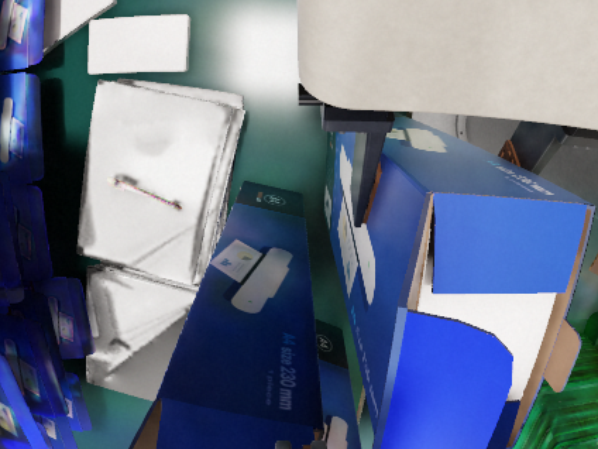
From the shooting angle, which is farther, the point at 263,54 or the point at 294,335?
the point at 263,54

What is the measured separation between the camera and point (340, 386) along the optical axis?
17.40 inches

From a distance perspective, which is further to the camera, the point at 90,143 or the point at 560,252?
the point at 90,143

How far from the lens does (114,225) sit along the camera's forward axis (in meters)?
0.444

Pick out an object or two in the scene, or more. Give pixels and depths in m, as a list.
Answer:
- blue carton (408, 388): 0.075 m

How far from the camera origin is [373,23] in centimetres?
11.1

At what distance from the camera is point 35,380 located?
13.48 inches

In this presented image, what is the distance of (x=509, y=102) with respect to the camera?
5.38 inches

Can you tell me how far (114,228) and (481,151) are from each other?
0.383m

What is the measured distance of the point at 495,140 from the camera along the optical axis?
64.9 centimetres

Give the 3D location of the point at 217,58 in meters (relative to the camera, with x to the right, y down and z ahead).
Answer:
(-0.089, -0.186, 0.445)

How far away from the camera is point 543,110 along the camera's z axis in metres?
0.139

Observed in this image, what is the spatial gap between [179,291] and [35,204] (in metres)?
0.208

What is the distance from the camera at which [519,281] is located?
0.450 feet

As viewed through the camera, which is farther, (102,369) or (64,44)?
(102,369)

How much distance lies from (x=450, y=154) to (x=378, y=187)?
41mm

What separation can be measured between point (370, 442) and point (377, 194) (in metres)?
1.631

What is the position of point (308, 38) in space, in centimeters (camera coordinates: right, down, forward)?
(0.3, -5.9, 12.6)
